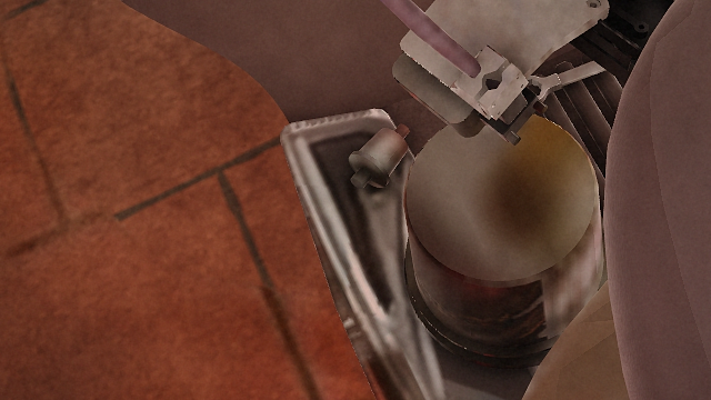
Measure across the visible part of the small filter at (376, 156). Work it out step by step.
True size ≈ 4.3 cm
Opposite edges: (358, 187), (392, 130)
Size in the image = √((392 − 358)² + (187 − 130)²) = 66 px
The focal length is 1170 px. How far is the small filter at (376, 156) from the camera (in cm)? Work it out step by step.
Distance = focal length × true size ÷ size in the image = 1170 × 4.3 ÷ 66 = 76.2 cm
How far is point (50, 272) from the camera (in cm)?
116.3
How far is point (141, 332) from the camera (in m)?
1.118
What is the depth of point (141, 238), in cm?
116.2
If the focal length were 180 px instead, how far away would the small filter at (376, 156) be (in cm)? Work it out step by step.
Distance = focal length × true size ÷ size in the image = 180 × 4.3 ÷ 66 = 11.7 cm
